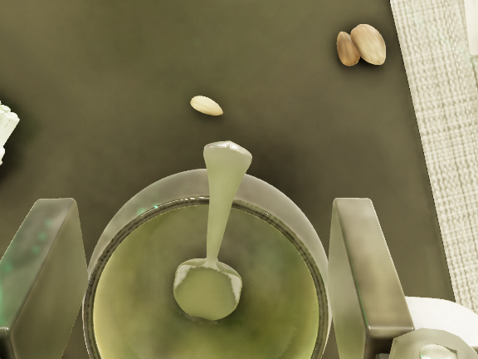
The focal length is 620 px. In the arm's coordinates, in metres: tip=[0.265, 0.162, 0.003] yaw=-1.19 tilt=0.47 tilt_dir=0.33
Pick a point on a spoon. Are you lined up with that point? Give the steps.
Spoon: pixel (196, 280)
Spot straight below the gripper: (216, 199)
Gap right in the image ~ -0.012 m
Gap up in the image ~ -0.047 m
Image right, in the arm's axes = (cos(yaw), sin(yaw)) = (cos(-1.19), sin(-1.19)) = (0.372, -0.928)
Image up, in the arm's axes = (-sin(yaw), cos(yaw)) = (0.928, 0.372)
Move = gap right * image right + gap up * image up = -0.012 * (0.372, -0.928) + (-0.047) * (0.928, 0.372) = (-0.048, -0.006) m
Target = tip + move = (0.265, 0.162) + (-0.048, -0.006) = (0.217, 0.156) m
Distance to move = sqrt((-0.048)**2 + (-0.006)**2) = 0.048 m
Lined up (within 0.02 m)? 0.048 >= 0.02, so no
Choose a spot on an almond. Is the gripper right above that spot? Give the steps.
Almond: pixel (375, 46)
Spot straight below the gripper: (216, 199)
Gap right in the image ~ 0.079 m
Gap up in the image ~ 0.070 m
Image right, in the arm's axes = (cos(yaw), sin(yaw)) = (cos(-1.19), sin(-1.19)) = (0.372, -0.928)
Image up, in the arm's axes = (-sin(yaw), cos(yaw)) = (0.928, 0.372)
Move = gap right * image right + gap up * image up = 0.079 * (0.372, -0.928) + 0.070 * (0.928, 0.372) = (0.094, -0.047) m
Target = tip + move = (0.265, 0.162) + (0.094, -0.047) = (0.359, 0.115) m
Distance to move = sqrt(0.094**2 + (-0.047)**2) = 0.105 m
Lined up (within 0.02 m)? 0.105 >= 0.02, so no
